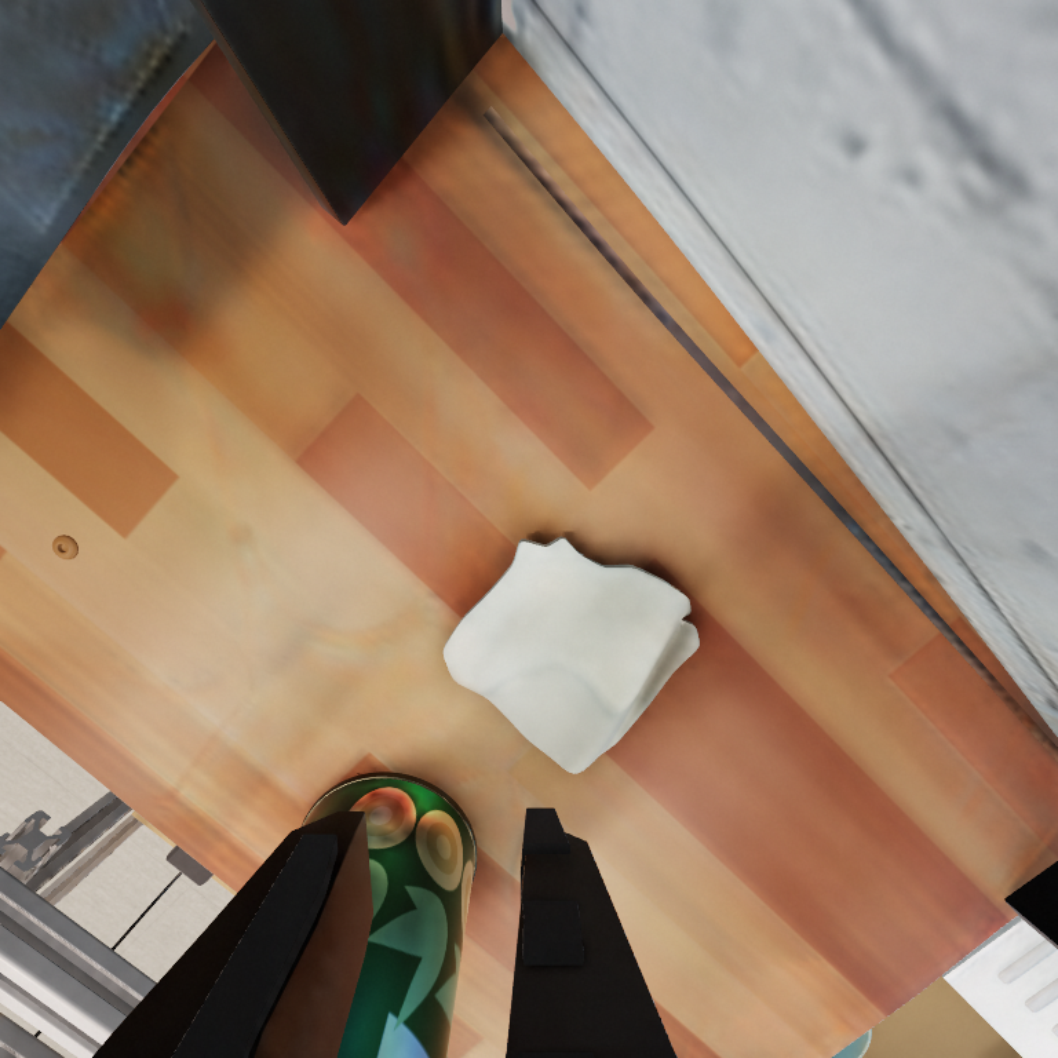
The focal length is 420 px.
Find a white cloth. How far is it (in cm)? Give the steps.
Location: (580, 642)
Endpoints: (507, 719), (632, 564)
Span in the image = sqrt((632 - 507)**2 + (719 - 564)**2) = 199 px
Physical span ~ 6.7 cm
Depth = focal length * physical span / span in the image = 420 * 6.7 / 199 = 14.1 cm
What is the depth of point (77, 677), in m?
0.145
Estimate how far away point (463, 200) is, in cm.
12.3
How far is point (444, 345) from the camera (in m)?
0.129
